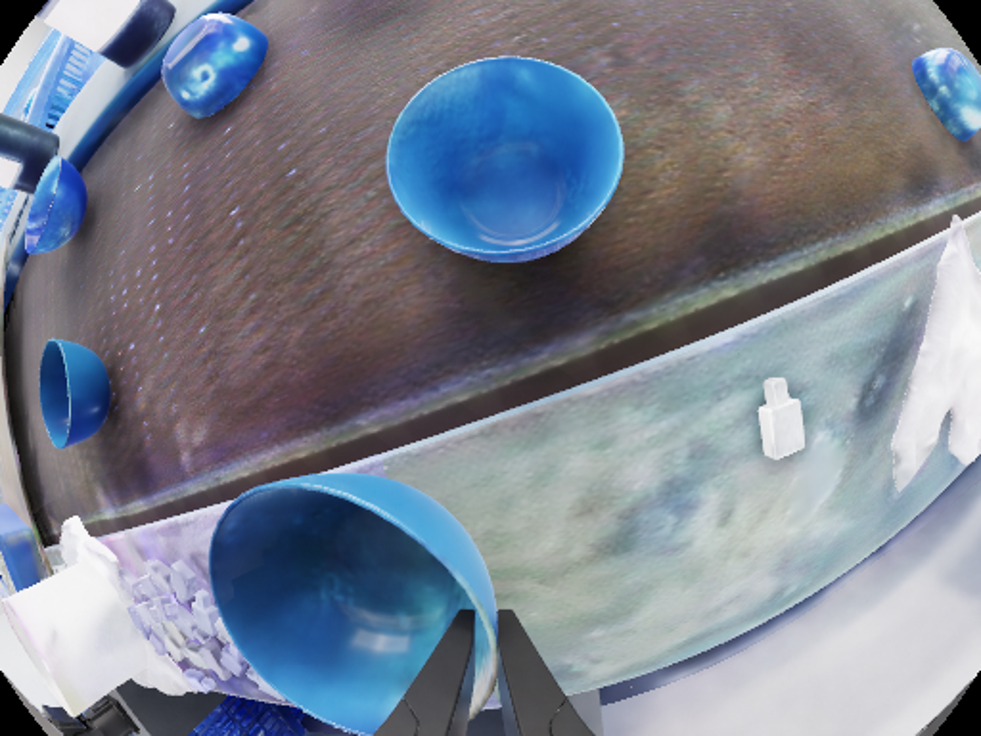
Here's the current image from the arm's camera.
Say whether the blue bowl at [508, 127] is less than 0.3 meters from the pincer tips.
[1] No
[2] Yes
[2]

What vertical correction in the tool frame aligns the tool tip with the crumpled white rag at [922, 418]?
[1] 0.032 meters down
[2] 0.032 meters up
[2]

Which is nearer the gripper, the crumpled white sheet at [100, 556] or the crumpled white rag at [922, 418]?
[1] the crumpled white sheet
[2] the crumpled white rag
[2]

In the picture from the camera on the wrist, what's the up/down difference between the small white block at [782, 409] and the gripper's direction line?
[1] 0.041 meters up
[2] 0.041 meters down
[1]

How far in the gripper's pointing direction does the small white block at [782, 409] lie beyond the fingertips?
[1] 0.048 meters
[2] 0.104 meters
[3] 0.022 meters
[1]

